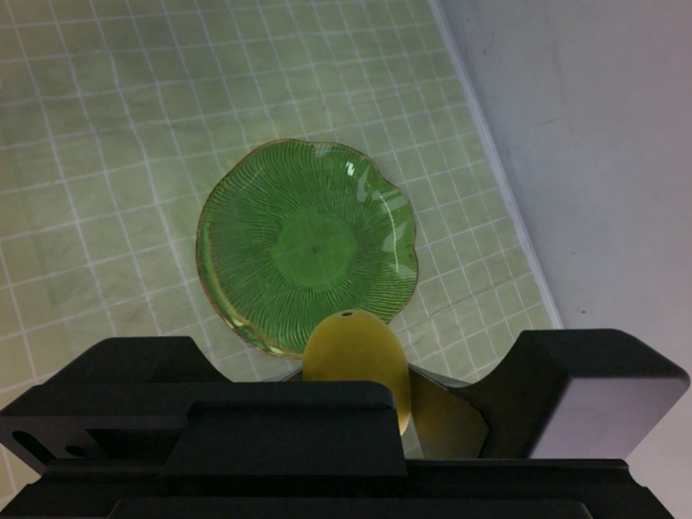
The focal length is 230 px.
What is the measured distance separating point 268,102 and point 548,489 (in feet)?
1.192

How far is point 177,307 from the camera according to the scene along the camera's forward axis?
250mm

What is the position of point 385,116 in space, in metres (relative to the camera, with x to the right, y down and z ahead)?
(0.053, -0.194, 0.319)

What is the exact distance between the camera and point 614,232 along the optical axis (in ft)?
0.841

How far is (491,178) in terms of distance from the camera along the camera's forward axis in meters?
0.343

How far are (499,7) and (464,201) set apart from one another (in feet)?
0.759

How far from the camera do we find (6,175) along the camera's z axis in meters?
0.232

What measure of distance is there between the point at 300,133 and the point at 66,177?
24.8cm

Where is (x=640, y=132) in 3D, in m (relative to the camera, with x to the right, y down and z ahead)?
(0.271, -0.117, 0.216)

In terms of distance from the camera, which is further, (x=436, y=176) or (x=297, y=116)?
(x=436, y=176)

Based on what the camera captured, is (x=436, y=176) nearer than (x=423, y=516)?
No

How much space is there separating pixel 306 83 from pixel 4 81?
0.308 meters

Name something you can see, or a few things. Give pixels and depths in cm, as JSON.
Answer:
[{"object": "green plate", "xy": [353, 225], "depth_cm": 28.9}]

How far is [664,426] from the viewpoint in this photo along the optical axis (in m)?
0.271

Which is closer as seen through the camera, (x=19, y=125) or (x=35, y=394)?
(x=35, y=394)

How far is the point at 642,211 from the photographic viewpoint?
0.231 metres

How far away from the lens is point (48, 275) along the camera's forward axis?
9.10 inches

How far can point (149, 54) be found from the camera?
10.56 inches
